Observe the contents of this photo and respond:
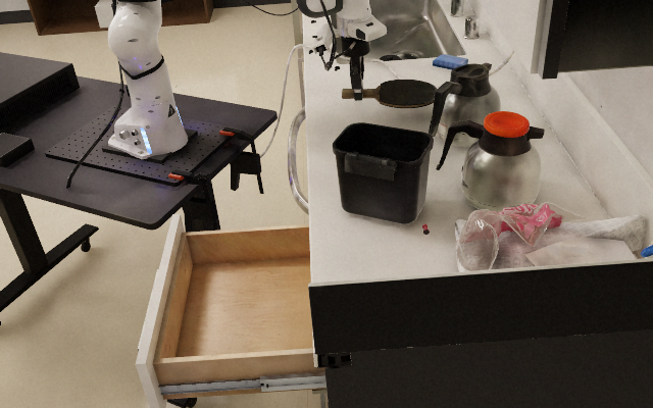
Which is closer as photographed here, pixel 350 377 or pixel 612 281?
pixel 612 281

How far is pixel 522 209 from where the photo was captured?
4.012 ft

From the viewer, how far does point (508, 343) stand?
3.629 ft

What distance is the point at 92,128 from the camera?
6.384ft

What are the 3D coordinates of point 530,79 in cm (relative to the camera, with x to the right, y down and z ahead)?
(55.8, -34.2, 180.0)

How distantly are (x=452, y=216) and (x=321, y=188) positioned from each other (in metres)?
0.308

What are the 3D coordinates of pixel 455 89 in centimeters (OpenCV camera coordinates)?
(30.3, -27.0, 154.3)

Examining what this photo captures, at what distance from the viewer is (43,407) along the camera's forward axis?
212.2 centimetres

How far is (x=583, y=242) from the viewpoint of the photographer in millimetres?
1222

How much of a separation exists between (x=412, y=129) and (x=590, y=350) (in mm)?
766

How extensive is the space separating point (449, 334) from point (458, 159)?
0.590m

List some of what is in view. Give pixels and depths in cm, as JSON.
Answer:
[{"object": "black bin", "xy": [392, 183], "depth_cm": 131.1}, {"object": "steel coffee pot", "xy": [494, 173], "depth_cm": 132.9}, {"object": "black paddle", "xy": [399, 97], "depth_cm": 171.1}, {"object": "plastic bag", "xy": [485, 233], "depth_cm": 112.6}]

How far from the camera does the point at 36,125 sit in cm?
200.7

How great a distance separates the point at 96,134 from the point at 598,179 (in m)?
1.359

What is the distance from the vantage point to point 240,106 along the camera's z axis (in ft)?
6.659

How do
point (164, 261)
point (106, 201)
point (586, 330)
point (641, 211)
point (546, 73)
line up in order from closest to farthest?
1. point (546, 73)
2. point (586, 330)
3. point (641, 211)
4. point (164, 261)
5. point (106, 201)

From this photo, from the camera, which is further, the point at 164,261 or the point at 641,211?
the point at 164,261

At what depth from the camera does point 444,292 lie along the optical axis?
3.389ft
